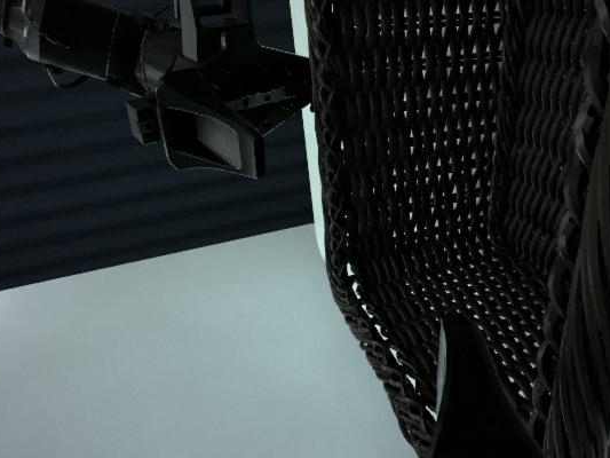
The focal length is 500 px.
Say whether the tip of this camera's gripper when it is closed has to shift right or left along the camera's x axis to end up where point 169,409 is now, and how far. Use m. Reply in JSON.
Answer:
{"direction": "left", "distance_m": 0.202}

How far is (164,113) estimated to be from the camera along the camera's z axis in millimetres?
267

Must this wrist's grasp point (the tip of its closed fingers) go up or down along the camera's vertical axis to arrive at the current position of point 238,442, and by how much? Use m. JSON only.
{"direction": "down", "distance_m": 0.186}

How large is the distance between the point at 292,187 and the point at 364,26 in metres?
1.349

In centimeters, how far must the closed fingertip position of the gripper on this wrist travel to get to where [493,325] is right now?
13.6

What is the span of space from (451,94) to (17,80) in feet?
4.414

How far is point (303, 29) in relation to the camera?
0.617 m

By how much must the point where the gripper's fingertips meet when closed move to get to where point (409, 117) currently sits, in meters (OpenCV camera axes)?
(-0.002, -0.081, 0.142)

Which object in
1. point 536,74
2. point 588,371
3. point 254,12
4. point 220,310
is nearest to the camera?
point 588,371

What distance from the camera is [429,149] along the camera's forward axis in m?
0.259

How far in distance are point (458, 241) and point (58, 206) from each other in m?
1.381

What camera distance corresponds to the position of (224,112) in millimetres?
245

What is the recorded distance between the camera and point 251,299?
2.423 feet

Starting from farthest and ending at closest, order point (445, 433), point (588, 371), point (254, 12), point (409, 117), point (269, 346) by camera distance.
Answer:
point (254, 12), point (269, 346), point (409, 117), point (588, 371), point (445, 433)

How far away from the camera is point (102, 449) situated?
51.2 cm

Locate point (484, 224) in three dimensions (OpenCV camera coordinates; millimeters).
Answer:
(99, -2, 276)

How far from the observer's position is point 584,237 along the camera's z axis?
0.091 m

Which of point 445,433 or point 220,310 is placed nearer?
point 445,433

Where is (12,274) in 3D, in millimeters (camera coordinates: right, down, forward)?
(-857, 132, 1484)

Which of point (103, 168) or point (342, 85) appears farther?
point (103, 168)

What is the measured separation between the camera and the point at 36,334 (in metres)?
0.722

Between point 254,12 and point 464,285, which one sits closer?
point 464,285

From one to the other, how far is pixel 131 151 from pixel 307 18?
1305mm

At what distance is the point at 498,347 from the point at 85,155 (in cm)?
140.0

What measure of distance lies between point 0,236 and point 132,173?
0.401 m

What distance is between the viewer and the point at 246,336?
2.158ft

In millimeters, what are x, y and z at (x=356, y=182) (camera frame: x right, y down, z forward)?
(28, -25, 269)
